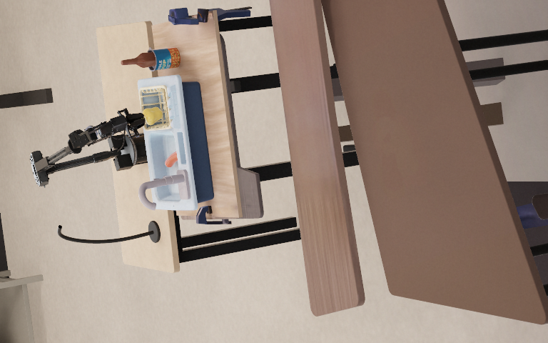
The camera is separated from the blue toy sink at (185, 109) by 4.4 m.
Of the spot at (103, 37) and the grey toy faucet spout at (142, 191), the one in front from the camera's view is the grey toy faucet spout at (142, 191).
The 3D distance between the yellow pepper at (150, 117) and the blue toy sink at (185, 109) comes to 0.2 m.
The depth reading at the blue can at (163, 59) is 4.5 m.
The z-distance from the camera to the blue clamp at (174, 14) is 4.3 m.
